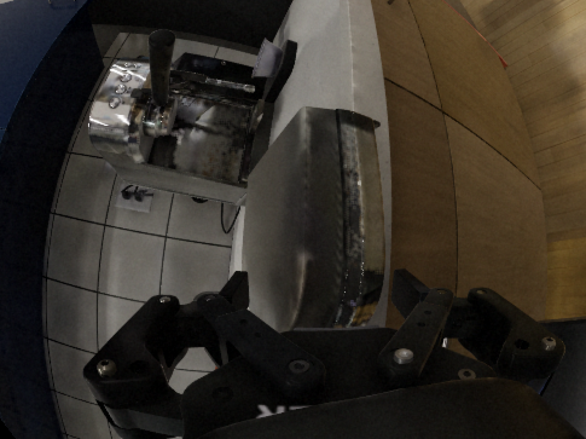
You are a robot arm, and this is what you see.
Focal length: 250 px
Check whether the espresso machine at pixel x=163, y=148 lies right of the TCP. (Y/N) N
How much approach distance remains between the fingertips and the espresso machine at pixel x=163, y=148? 24.9 centimeters
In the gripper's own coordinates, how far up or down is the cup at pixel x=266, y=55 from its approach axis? Up: 29.5 centimeters
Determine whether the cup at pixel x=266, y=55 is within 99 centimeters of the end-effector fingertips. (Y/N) Y
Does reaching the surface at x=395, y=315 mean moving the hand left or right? Right
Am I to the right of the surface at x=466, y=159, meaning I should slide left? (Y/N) N
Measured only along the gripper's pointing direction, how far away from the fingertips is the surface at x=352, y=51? 6.7 centimeters
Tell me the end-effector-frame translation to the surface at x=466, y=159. Right: 23.7 centimeters, up: 10.3 centimeters and forward: 17.5 centimeters
